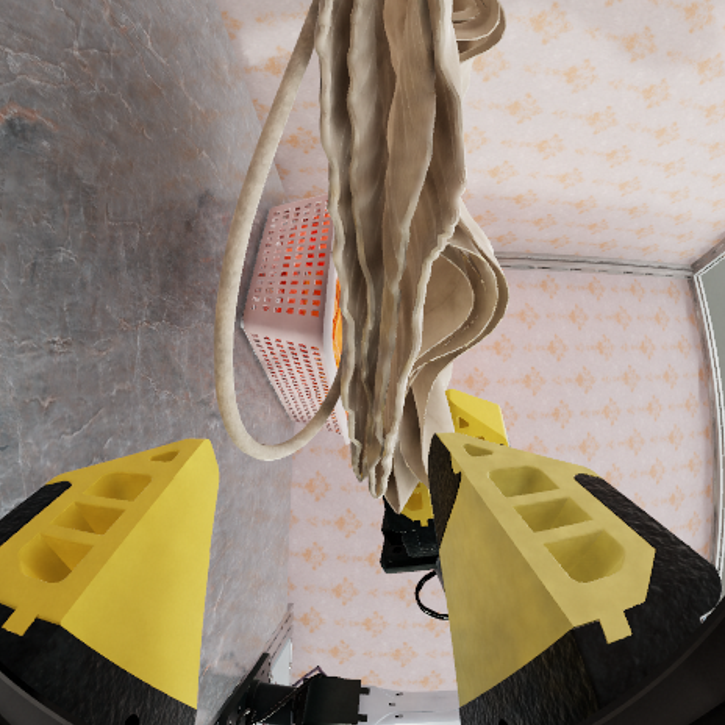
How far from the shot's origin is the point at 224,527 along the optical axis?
38.5 centimetres

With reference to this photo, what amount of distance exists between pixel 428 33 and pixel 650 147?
0.648m

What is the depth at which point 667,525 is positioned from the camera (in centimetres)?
71.7

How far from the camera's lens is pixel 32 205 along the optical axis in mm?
133

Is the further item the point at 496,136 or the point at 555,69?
the point at 496,136

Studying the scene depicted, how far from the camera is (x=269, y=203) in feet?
1.705

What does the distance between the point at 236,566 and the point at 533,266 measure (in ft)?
2.651

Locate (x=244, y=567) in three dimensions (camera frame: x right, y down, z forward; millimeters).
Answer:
(-137, 249, 441)

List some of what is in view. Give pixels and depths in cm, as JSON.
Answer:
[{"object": "light pink plastic basket", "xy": [271, 325], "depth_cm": 42.4}, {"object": "beige shorts", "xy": [396, 200], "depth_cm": 9.6}]

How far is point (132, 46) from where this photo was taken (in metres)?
0.174

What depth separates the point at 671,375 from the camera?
31.28 inches

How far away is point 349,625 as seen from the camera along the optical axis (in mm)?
717

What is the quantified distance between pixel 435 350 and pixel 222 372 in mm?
95

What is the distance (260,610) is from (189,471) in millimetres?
536

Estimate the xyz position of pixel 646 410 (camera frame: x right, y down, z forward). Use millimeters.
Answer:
(641, 120, 782)

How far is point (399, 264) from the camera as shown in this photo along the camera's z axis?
10.3cm

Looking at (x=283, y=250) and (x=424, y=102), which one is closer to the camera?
(x=424, y=102)

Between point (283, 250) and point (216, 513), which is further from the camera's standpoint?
point (283, 250)
